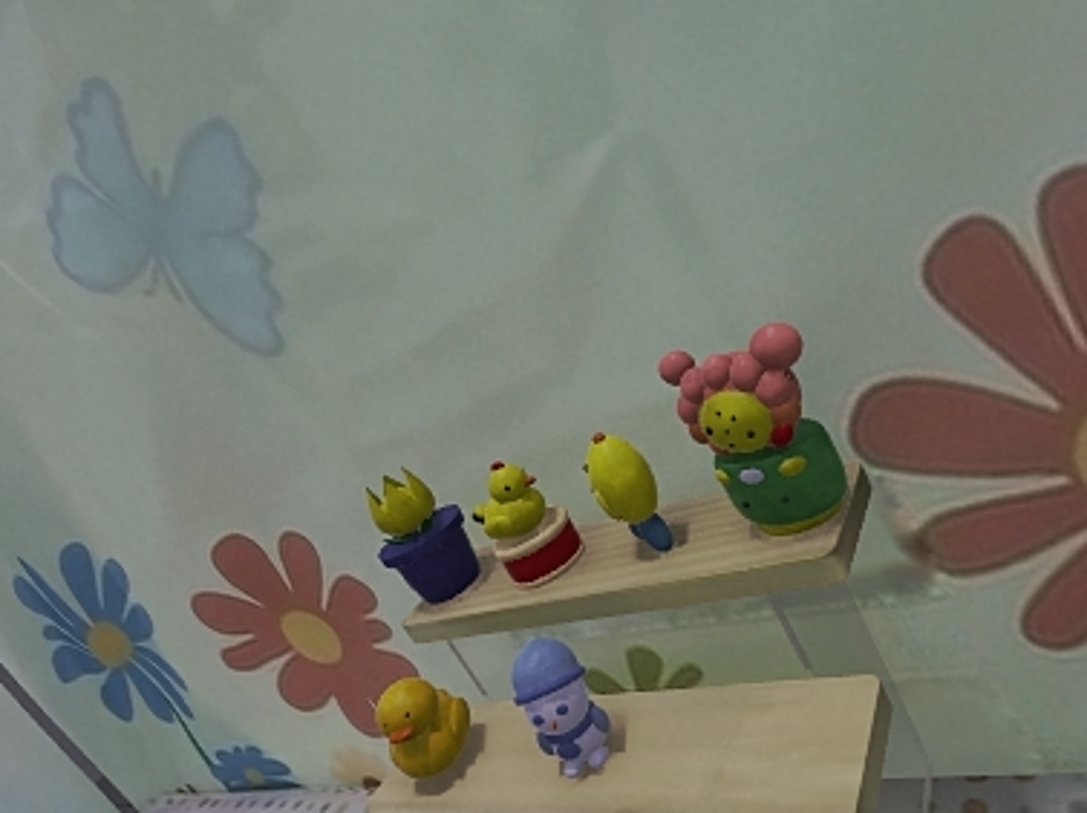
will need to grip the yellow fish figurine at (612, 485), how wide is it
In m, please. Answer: 0.021
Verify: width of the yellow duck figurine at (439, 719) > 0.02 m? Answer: Yes.
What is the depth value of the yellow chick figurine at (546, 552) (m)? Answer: 0.293
